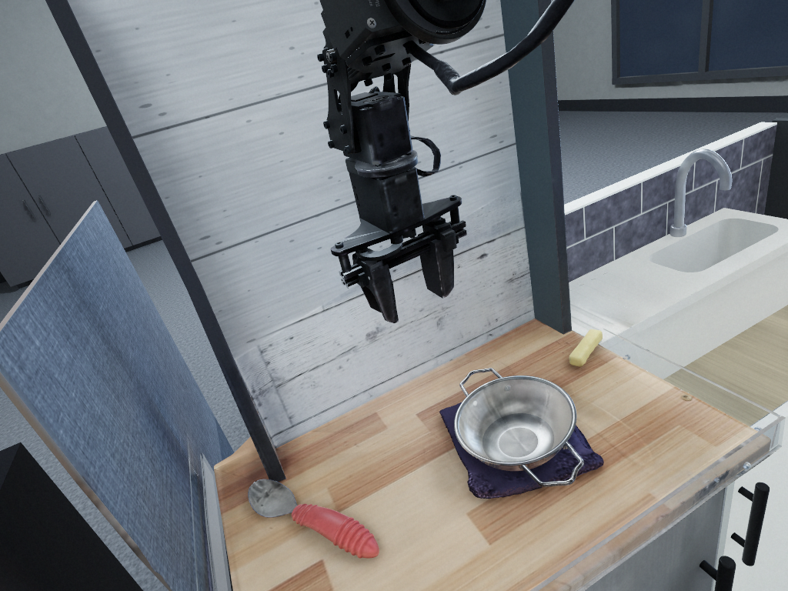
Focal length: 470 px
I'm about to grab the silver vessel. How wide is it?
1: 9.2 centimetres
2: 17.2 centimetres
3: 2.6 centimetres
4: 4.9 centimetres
1
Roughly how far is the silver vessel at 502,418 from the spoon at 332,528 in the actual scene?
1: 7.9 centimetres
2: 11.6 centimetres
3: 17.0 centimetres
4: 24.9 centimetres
3
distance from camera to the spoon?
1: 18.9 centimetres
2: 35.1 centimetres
2
